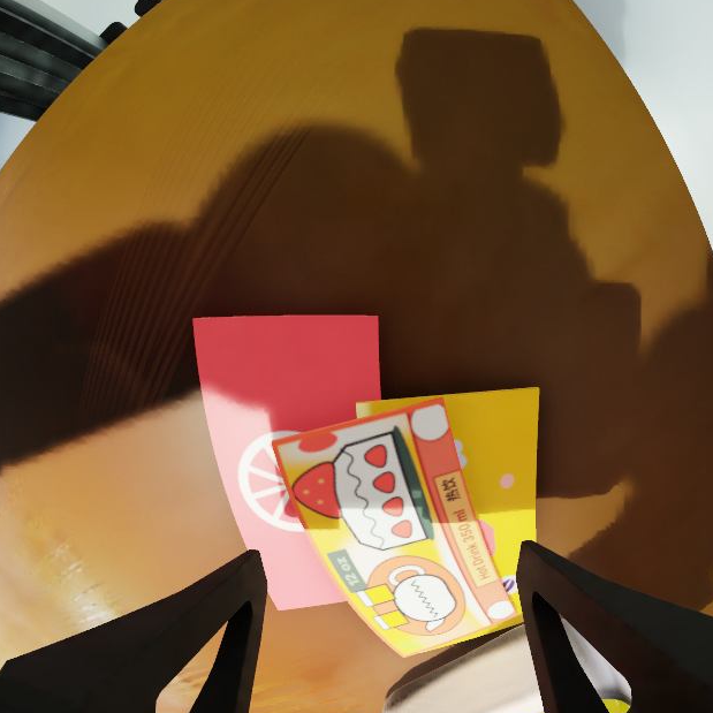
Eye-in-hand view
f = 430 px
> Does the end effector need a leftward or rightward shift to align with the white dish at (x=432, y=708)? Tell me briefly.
Should be right.
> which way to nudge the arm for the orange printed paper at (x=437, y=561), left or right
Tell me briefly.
Should be right.
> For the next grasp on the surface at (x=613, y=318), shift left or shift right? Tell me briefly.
Looks like right.
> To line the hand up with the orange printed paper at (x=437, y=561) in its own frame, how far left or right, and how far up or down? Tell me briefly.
Shift 1.8 centimeters to the right and 2.4 centimeters down.
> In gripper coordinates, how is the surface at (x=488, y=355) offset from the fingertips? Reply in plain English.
Roughly 3.1 centimeters to the right, 4.9 centimeters up and 3.9 centimeters forward.
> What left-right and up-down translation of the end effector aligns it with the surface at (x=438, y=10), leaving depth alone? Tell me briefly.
Correction is 1.5 centimeters to the right and 16.3 centimeters up.
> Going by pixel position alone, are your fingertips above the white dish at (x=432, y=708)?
Yes.
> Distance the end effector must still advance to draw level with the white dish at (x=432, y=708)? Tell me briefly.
Roughly 1.1 centimeters ahead of the tips.
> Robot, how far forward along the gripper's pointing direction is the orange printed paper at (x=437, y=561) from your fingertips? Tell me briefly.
3.0 centimeters or so.
